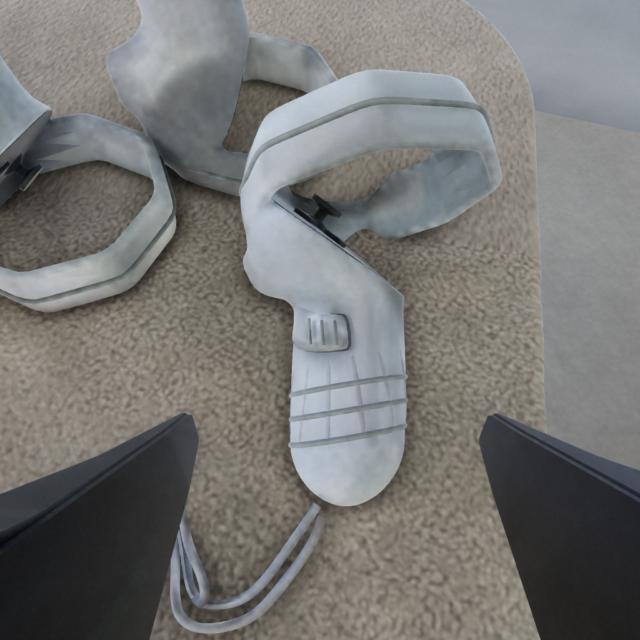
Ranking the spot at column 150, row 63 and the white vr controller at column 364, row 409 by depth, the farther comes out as the spot at column 150, row 63.
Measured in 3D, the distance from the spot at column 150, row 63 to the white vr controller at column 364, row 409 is 6 in.
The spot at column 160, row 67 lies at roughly 8 in from the camera.
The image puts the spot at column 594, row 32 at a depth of 64 in.
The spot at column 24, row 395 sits 8 in from the camera.
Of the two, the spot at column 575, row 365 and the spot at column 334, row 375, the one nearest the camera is the spot at column 334, row 375.
